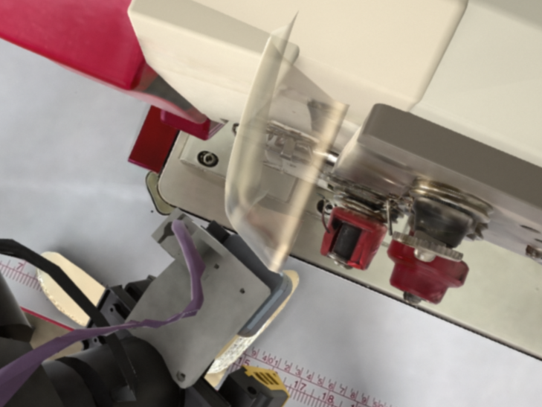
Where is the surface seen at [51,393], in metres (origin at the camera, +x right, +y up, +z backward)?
(-0.083, -0.072, -0.244)

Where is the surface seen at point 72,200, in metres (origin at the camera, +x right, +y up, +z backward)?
(-0.172, 0.003, -0.550)

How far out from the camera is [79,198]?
550 mm

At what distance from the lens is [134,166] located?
0.554 meters

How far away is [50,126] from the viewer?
560 mm

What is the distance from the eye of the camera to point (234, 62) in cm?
13.0

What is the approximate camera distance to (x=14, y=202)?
1.803 feet

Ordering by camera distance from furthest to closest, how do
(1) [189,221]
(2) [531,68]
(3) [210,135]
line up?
(1) [189,221]
(3) [210,135]
(2) [531,68]

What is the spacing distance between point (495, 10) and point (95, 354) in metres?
0.264

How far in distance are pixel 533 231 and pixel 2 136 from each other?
0.506 metres

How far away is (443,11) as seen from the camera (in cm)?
11.3

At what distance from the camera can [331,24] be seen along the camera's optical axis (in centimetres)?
12.0

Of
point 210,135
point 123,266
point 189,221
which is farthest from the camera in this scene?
point 123,266

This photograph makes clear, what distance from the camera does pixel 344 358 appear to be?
0.528 m

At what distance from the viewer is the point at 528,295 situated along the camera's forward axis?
0.528m

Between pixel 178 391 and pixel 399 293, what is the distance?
258 millimetres

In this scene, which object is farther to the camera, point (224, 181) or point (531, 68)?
point (224, 181)

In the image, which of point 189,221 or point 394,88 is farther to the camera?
point 189,221

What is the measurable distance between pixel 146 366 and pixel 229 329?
1.85 inches

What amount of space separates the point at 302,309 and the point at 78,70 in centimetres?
40.4

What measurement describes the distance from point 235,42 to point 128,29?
0.038 metres

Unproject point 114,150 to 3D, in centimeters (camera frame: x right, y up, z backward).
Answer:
(-13.7, 4.7, -55.6)
